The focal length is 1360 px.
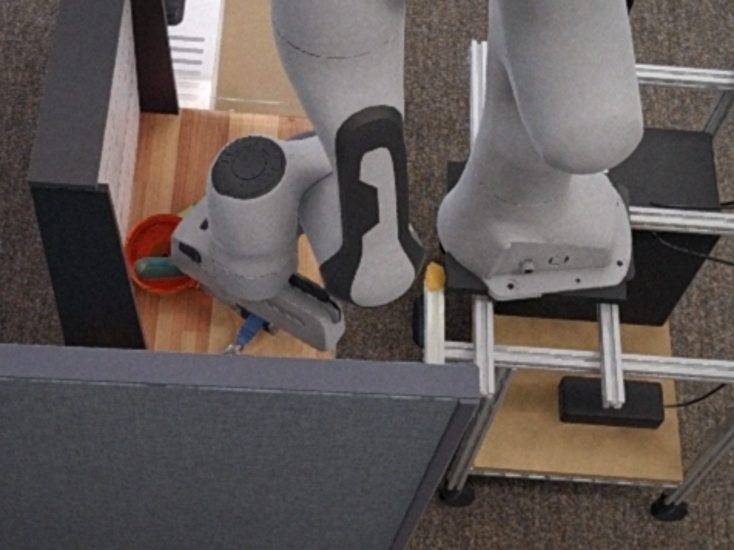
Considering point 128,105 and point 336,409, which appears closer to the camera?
point 336,409

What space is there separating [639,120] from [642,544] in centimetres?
94.8

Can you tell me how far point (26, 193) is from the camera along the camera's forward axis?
2.177m

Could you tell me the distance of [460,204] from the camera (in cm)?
151.1

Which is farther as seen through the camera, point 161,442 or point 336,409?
point 161,442

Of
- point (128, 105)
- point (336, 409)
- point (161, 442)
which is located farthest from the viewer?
point (128, 105)

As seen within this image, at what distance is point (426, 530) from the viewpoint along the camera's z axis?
1974 millimetres

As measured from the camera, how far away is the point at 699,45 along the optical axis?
2456mm

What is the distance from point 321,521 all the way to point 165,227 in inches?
15.75

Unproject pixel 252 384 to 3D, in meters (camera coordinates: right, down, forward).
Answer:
(-0.103, 0.098, 1.216)

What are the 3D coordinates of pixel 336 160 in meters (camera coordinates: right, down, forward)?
(-0.025, -0.096, 1.138)

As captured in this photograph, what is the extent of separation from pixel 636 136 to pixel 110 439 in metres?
0.589

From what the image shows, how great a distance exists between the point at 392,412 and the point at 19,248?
1052 millimetres

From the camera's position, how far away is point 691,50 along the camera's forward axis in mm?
2449

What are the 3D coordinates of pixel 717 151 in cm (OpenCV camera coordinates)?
(59.9, -21.1, 234.7)

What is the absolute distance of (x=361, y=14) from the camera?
103.7 centimetres

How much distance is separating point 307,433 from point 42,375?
0.271 meters

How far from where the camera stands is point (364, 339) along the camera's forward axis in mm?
2111

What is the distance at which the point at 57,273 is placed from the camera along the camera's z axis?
1.309 metres

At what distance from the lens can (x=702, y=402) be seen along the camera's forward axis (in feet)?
6.942

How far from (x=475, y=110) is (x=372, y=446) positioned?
516mm

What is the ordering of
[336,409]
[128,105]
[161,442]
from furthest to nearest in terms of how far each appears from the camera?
[128,105] → [161,442] → [336,409]
